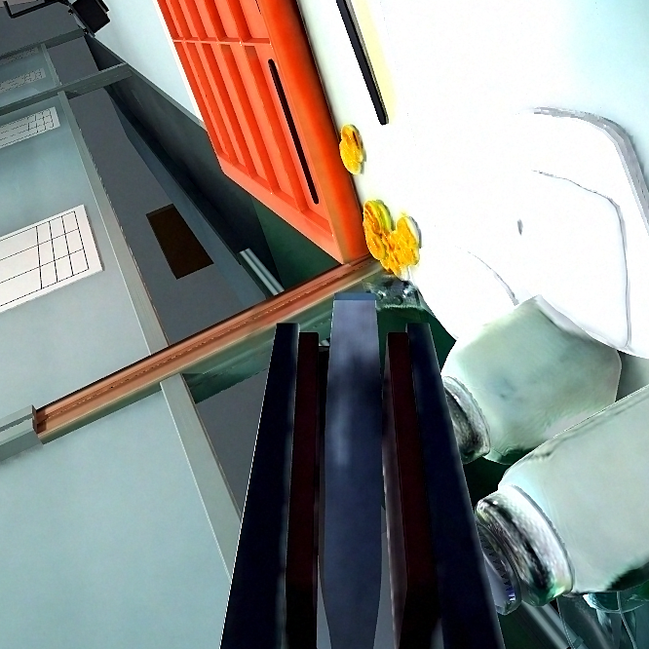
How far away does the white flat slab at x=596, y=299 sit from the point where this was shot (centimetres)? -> Somewhere near 32.6 centimetres.
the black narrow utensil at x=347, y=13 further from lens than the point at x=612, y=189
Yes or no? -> Yes.
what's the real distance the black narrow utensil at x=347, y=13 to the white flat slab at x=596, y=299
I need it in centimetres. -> I'd say 26.3 centimetres.
